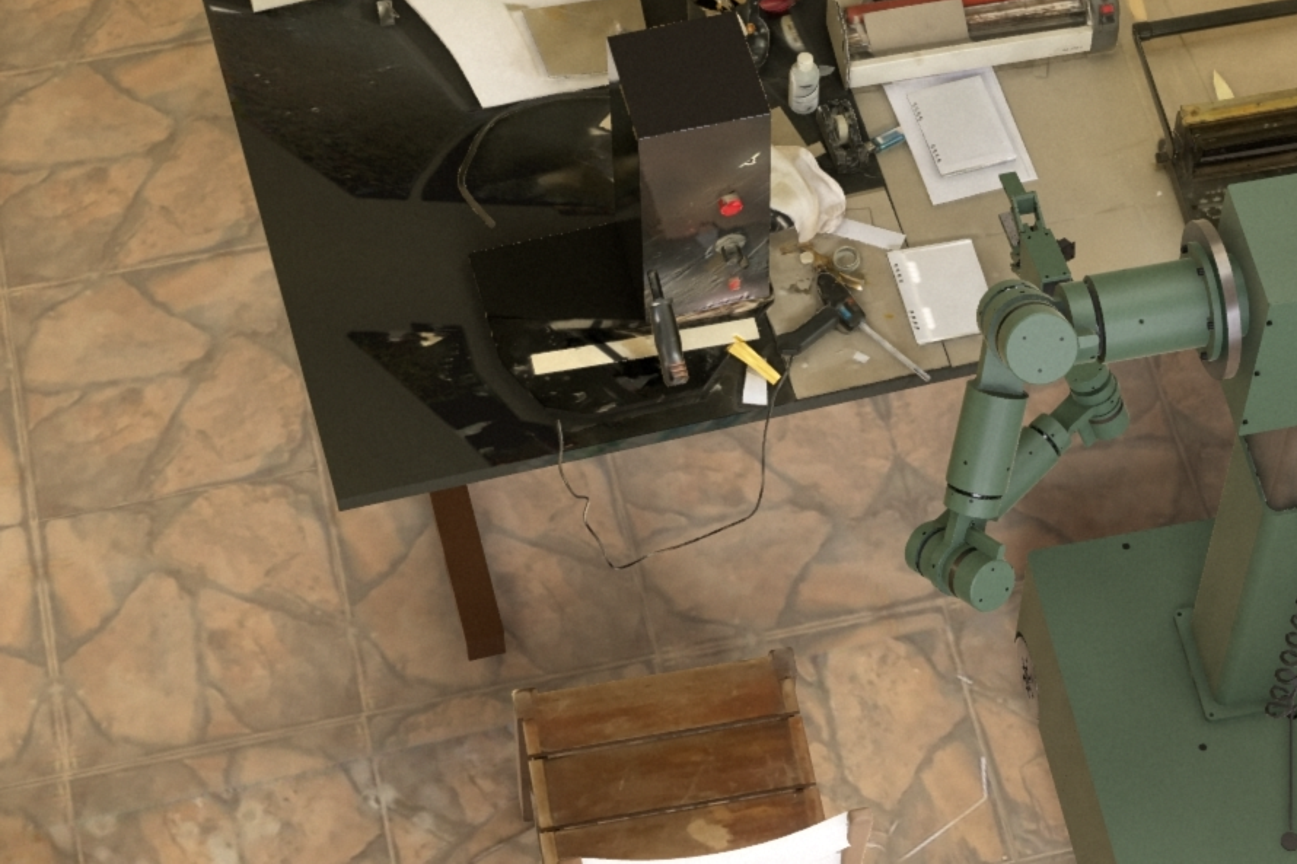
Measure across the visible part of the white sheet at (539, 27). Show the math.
Physical span ~ 28.3 cm
Opposite edges: (446, 46), (641, 8)
Apparent span = sqrt((641 - 446)**2 + (46 - 8)**2) = 199 px
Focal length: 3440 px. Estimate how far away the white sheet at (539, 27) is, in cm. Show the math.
Depth = focal length * physical span / apparent span = 3440 * 28.3 / 199 = 489.2 cm
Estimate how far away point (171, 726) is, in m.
5.181
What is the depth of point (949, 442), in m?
5.472
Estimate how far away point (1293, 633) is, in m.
4.646
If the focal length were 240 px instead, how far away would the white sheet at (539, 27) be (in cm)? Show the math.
Depth = focal length * physical span / apparent span = 240 * 28.3 / 199 = 34.1 cm
